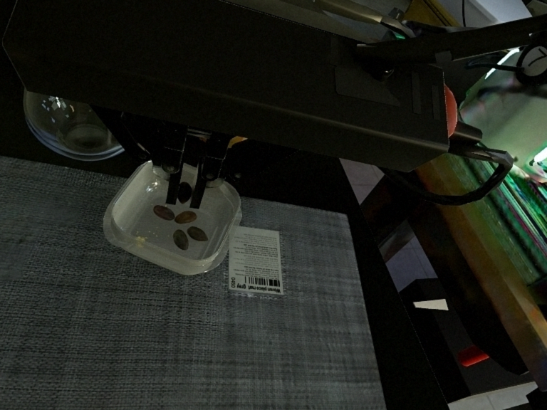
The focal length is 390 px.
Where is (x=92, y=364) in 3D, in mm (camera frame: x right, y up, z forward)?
(-112, -99, 241)

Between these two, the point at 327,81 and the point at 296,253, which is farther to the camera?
the point at 296,253

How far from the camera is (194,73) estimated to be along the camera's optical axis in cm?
10.6

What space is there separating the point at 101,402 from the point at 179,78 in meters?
0.211

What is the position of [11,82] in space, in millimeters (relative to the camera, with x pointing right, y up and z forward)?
(-240, 112, 356)

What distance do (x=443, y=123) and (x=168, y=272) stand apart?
0.228 meters

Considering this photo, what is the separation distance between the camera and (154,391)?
243mm

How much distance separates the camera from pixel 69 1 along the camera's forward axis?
0.331 feet

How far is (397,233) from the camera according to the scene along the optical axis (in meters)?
0.628

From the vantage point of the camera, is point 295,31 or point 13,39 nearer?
point 13,39

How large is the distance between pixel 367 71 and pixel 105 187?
26.0cm

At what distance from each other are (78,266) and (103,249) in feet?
0.068

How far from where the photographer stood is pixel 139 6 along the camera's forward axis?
10.7 centimetres

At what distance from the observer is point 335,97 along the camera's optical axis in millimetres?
118

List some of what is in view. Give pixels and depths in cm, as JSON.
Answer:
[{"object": "almond", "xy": [180, 240], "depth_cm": 30.2}]

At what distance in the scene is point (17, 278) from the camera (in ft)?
0.840

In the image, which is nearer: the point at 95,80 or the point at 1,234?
the point at 95,80

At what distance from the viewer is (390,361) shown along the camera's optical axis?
313 mm
